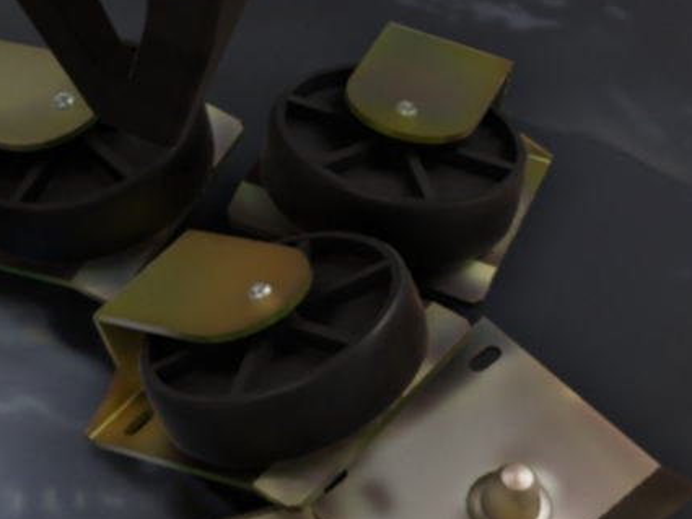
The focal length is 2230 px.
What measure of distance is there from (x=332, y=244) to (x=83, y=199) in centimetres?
4.5

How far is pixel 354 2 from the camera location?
477 millimetres

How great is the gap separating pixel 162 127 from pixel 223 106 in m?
0.129

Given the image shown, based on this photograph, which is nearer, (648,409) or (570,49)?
(648,409)

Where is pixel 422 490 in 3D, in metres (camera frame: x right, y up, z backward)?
(0.013, -0.039, -0.375)

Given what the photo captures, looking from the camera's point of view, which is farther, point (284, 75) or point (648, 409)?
point (284, 75)

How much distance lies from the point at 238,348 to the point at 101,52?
78 millimetres

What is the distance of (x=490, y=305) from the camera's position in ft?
1.408

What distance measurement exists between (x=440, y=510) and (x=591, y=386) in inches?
2.30

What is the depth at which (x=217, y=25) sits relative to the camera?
29.4 centimetres

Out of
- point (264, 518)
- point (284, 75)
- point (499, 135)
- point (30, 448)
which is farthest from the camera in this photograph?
point (284, 75)

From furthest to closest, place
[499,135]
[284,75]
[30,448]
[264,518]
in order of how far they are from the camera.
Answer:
[284,75] → [499,135] → [30,448] → [264,518]

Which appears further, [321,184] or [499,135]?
[499,135]

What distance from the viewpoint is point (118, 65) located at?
0.324 metres

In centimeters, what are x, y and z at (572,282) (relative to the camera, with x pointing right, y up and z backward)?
(4.4, -0.4, -43.4)

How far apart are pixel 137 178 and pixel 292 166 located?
1.14 inches

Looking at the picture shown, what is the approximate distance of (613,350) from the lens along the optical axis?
0.425 meters

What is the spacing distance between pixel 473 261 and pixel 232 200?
0.047 metres

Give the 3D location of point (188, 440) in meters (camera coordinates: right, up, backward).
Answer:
(-0.027, -0.031, -0.376)

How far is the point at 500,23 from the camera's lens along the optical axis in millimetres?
477

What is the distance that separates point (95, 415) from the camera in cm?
40.0

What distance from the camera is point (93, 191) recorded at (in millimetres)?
404

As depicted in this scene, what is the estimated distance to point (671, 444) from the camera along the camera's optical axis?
0.412 m
